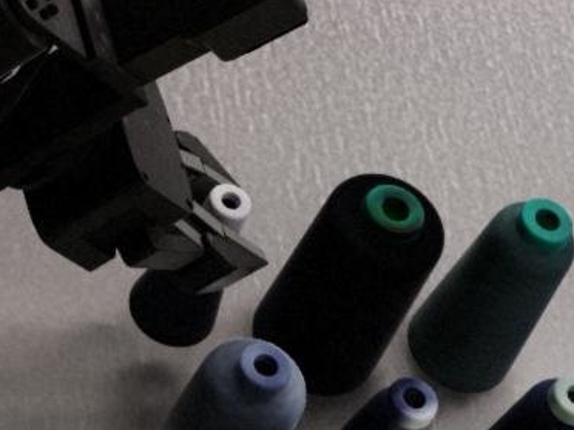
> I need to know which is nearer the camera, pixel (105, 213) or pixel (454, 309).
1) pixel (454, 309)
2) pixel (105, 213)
2
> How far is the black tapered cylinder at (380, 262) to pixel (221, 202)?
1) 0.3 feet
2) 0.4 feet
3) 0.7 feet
1
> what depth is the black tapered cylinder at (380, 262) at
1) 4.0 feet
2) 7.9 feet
1
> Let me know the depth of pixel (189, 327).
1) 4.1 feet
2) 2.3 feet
1
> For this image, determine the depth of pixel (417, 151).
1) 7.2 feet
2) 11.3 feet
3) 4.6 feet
3
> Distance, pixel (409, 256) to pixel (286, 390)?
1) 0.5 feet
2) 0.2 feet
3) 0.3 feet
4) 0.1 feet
3
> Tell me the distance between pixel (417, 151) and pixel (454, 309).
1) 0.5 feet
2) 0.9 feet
1
